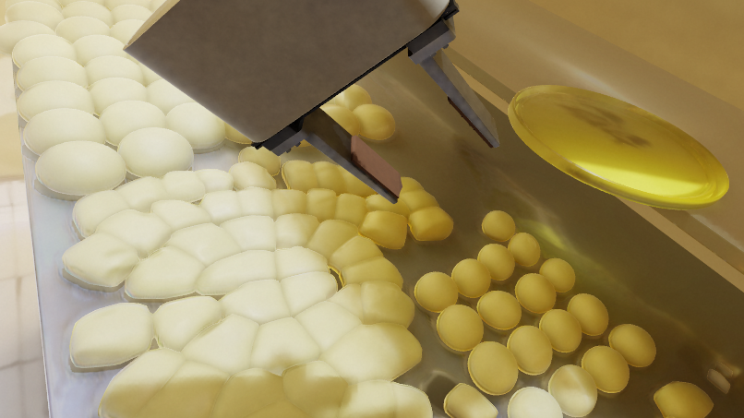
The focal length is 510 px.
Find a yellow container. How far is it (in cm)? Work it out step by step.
Position in the image: (647, 147)
Edges: (510, 102), (724, 193)
Span in the image = √((724 - 510)² + (193 - 102)²) = 233 px
True span ≈ 21.4 cm
Depth = focal length × true span / span in the image = 510 × 21.4 / 233 = 46.8 cm
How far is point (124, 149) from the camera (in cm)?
61.3
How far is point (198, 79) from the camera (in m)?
0.264
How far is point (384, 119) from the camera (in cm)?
84.4
